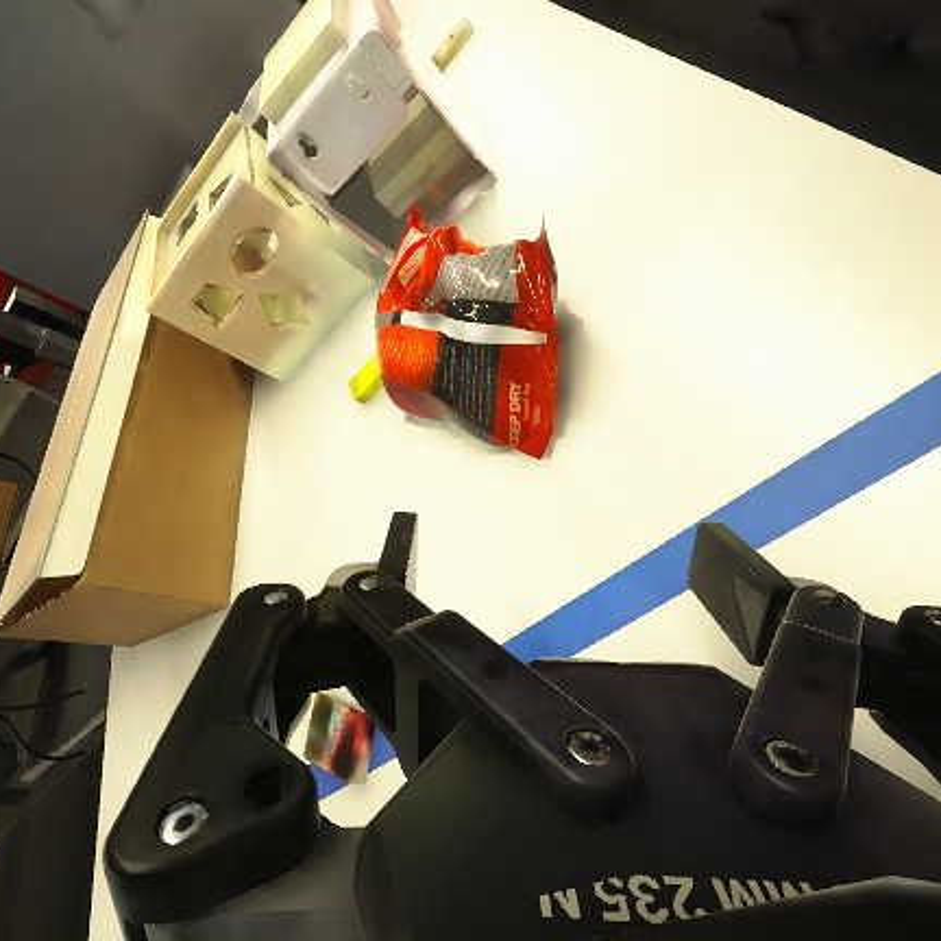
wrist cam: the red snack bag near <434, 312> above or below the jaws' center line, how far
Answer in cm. 5.7 up
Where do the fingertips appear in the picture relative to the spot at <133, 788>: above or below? Above.
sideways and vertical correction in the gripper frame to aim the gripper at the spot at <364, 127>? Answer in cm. 9.1 left, 17.5 up
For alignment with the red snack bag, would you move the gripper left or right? left
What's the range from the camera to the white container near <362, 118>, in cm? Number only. 36.2
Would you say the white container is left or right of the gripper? left
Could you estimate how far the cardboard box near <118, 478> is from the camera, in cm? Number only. 43.7
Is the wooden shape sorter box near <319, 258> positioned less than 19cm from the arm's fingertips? No.
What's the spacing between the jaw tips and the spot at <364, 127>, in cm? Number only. 33.5
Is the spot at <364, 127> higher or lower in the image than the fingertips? Higher.
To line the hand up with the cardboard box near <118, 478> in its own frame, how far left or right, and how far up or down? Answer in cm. 30.3 left, 7.9 down
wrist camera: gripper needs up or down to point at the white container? up
